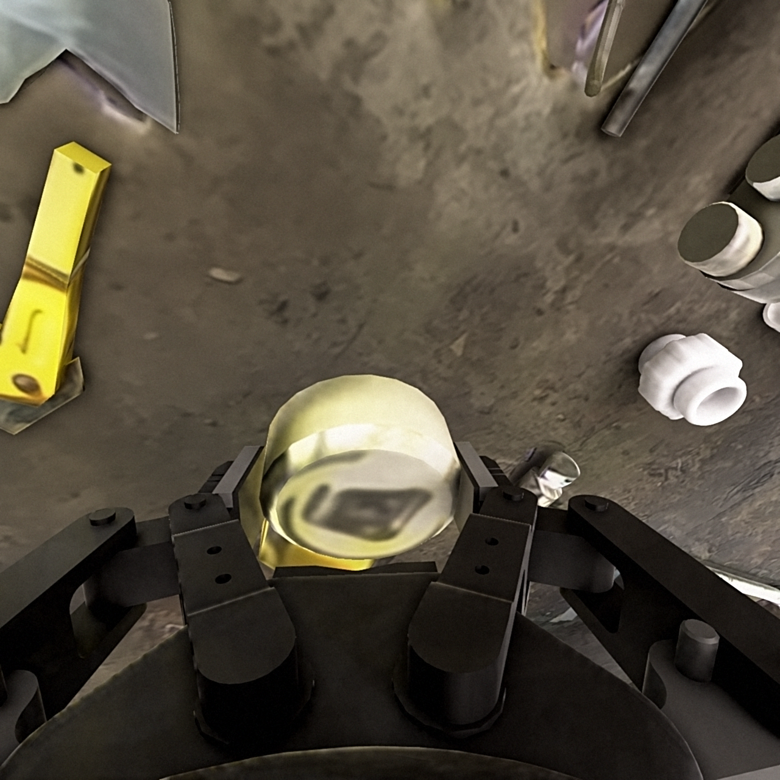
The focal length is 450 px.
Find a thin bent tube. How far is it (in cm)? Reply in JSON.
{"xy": [611, 20], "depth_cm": 17.1}
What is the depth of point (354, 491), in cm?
12.9
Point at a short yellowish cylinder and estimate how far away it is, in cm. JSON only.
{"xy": [336, 505], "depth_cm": 13.2}
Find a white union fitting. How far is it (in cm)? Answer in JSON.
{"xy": [698, 361], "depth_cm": 32.0}
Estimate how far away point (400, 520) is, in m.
0.139
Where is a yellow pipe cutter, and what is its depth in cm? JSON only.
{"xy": [37, 296], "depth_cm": 25.5}
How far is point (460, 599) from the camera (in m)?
0.064
